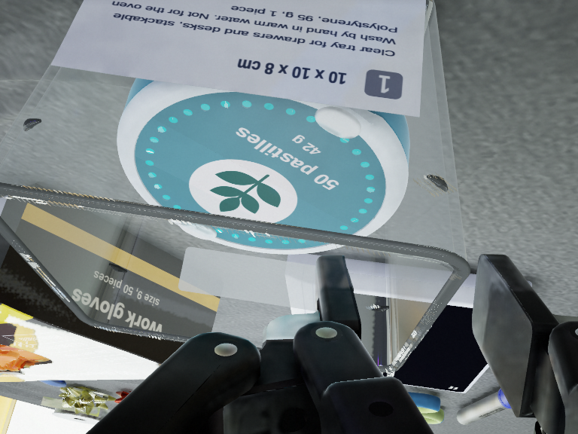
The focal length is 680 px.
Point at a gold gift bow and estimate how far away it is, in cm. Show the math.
Position in the image: (71, 395)
Endpoints: (85, 412), (88, 388)
Span in the image = √((88 − 85)² + (412 − 388)²) = 24 px
Physical span ≈ 3.2 cm
Depth = focal length × physical span / span in the image = 680 × 3.2 / 24 = 90.7 cm
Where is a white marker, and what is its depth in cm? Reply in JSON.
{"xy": [469, 416], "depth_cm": 59.1}
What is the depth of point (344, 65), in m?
0.149
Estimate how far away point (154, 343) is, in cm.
35.9
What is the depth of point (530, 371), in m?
0.136
